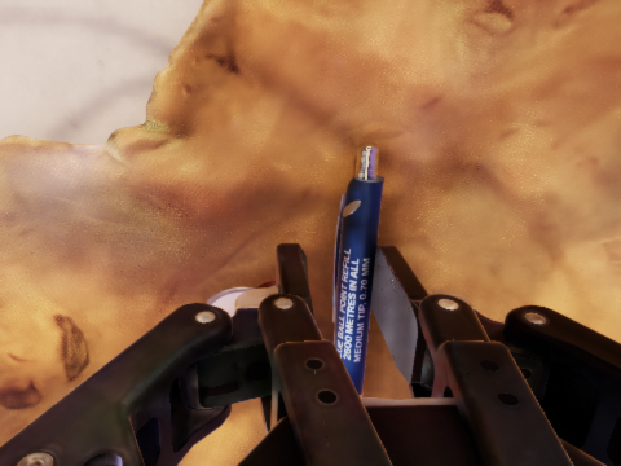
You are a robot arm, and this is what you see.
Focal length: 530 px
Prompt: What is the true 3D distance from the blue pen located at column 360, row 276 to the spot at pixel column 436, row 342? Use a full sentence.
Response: A straight line from the blue pen located at column 360, row 276 to the spot at pixel column 436, row 342 would be 5.8 cm long.

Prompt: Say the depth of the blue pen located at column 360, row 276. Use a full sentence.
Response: In camera coordinates, the blue pen located at column 360, row 276 has a depth of 16.9 cm.

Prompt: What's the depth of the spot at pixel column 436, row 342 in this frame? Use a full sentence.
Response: In this image, the depth of the spot at pixel column 436, row 342 is roughly 11.3 cm.

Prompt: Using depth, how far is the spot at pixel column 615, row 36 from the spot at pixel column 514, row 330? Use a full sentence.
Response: The distance of the spot at pixel column 615, row 36 from the spot at pixel column 514, row 330 is about 7.5 cm.

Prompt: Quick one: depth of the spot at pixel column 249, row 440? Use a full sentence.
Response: From the viewpoint of this photo, the spot at pixel column 249, row 440 is 20.7 cm away.

